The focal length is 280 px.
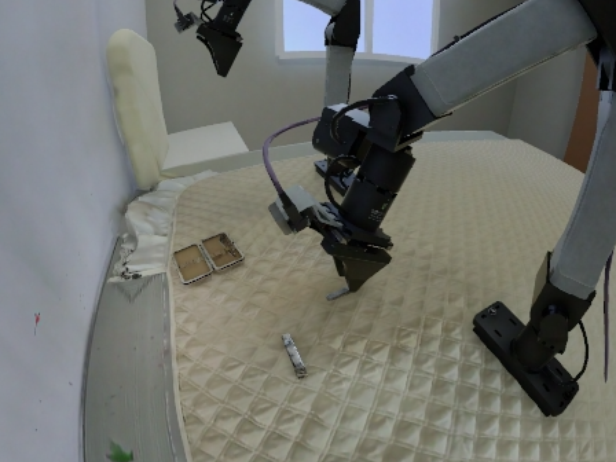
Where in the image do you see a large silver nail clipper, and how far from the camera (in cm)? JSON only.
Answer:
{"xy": [290, 348], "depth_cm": 34.6}

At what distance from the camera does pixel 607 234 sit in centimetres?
15.2

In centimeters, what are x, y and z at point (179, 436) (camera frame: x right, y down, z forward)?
(-16.0, 24.7, 25.5)

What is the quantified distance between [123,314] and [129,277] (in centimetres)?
9.6

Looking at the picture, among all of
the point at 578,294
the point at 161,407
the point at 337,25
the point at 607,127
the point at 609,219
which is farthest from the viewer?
the point at 337,25

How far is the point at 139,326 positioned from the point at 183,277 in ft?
0.39

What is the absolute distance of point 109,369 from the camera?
32.0 centimetres

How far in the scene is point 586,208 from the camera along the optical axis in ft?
0.54

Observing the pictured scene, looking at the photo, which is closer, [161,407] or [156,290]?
[161,407]

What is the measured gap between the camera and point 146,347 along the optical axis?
360mm

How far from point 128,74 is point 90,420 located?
87.3cm

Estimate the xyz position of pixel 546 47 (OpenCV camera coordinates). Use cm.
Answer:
(18.8, -15.1, 13.4)

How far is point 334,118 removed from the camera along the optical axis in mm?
267

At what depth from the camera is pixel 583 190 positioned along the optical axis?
0.17 m

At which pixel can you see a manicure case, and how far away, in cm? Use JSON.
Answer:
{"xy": [191, 263], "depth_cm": 49.1}

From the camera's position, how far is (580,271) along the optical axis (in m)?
0.18

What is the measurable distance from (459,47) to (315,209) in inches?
8.60

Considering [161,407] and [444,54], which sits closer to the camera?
[444,54]

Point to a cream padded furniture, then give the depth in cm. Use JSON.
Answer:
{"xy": [128, 51], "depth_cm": 61.0}

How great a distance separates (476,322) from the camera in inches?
13.36
